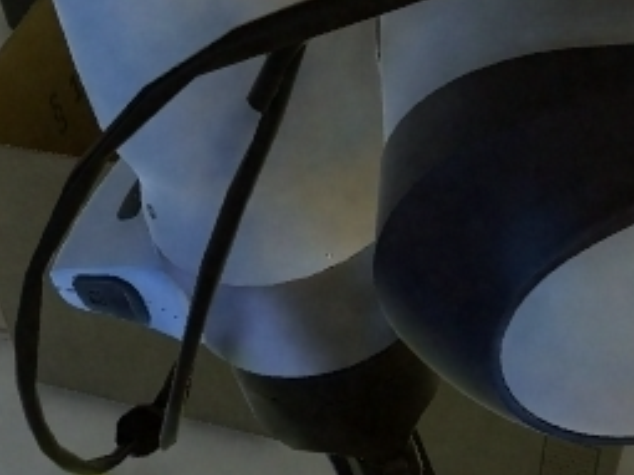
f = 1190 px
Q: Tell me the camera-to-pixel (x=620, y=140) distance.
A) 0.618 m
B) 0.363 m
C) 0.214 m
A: C
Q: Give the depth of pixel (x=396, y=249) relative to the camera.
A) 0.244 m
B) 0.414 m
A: A
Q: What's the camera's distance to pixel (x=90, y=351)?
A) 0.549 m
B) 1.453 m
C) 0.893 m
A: C
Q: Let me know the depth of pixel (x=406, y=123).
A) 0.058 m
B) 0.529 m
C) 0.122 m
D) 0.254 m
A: D
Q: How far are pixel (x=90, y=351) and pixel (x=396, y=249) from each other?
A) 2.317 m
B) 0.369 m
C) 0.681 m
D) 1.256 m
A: C
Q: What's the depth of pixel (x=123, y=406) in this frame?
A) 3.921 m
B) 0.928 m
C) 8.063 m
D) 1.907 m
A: B
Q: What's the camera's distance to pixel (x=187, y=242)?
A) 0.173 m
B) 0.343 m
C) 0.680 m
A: B
